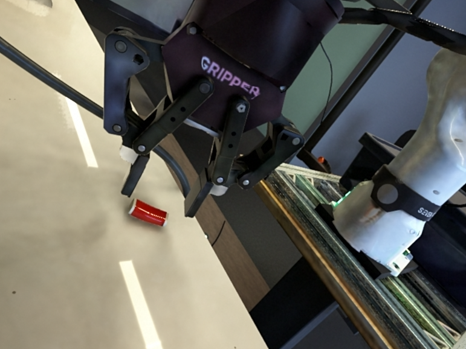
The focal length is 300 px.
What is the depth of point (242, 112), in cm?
19.0
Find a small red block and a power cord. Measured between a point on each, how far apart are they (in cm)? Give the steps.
Small red block: pixel (137, 210), depth ~ 23.4 cm
Power cord: pixel (45, 77), depth ~ 21.0 cm
Gap in the image plane ~ 11.0 cm
Depth gap = 23.4 - 21.0 = 2.4 cm
Total distance = sqrt(gap in the image plane**2 + depth gap**2) = sqrt(11.0**2 + 2.4**2) = 11.3 cm
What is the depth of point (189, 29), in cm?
16.6
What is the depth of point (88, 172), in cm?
25.0
